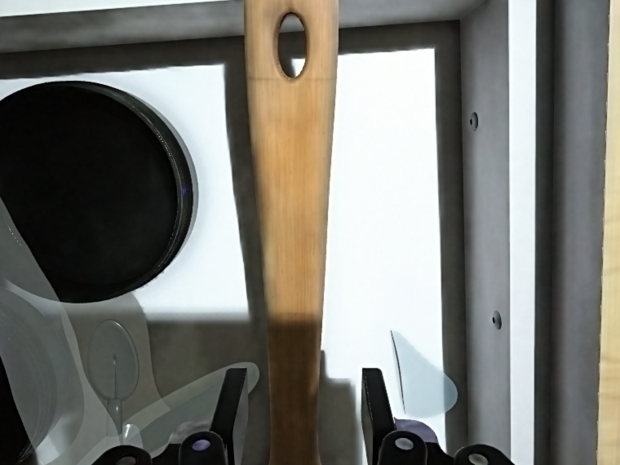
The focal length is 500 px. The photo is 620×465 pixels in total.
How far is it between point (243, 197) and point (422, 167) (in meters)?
0.084

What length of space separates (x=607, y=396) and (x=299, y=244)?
11.4 cm

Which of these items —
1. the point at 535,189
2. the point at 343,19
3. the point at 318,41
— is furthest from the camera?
the point at 343,19

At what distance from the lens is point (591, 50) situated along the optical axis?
0.503 feet

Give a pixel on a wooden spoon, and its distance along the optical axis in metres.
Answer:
[281, 144], 0.169 metres

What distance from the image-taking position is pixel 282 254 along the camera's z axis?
18.2 centimetres

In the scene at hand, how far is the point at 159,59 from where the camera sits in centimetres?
22.2

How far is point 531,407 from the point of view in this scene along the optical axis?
197 millimetres

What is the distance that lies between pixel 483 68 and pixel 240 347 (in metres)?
0.166

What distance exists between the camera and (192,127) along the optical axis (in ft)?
0.747

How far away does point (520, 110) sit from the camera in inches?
6.99

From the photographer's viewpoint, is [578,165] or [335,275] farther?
[335,275]

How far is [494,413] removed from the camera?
8.46 inches

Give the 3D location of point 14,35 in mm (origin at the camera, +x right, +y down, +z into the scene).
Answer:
(-114, -76, 193)

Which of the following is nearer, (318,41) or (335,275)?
(318,41)

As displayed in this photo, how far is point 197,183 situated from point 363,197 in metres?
0.077

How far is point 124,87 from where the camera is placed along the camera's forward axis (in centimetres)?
22.4

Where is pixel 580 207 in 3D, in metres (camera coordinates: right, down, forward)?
(0.090, -0.008, 0.166)
